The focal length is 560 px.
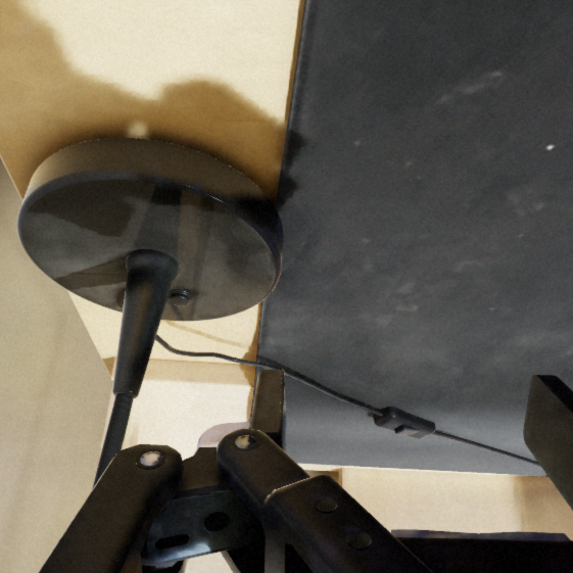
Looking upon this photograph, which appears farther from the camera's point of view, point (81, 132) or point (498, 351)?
point (498, 351)

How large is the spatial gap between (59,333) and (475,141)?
0.638 metres

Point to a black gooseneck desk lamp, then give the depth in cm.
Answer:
[96, 219], 23.6 cm

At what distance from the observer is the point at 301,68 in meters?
0.192

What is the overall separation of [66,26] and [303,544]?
175 mm

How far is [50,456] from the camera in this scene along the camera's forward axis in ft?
2.130

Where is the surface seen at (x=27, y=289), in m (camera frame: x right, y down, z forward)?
(-0.346, 0.004, 0.755)

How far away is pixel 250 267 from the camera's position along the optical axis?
0.261 metres

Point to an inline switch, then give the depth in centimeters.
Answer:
(418, 426), 43.5 centimeters

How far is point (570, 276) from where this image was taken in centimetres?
29.6

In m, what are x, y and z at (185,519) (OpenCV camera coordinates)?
(-0.020, 0.046, 0.110)

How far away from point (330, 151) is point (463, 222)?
77 millimetres

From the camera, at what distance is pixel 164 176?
0.215m

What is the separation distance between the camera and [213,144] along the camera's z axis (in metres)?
0.228

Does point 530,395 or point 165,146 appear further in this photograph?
point 165,146

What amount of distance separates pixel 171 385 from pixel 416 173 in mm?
257

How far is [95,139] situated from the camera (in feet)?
0.747

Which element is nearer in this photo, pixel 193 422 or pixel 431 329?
pixel 431 329

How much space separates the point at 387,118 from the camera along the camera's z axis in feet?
0.686
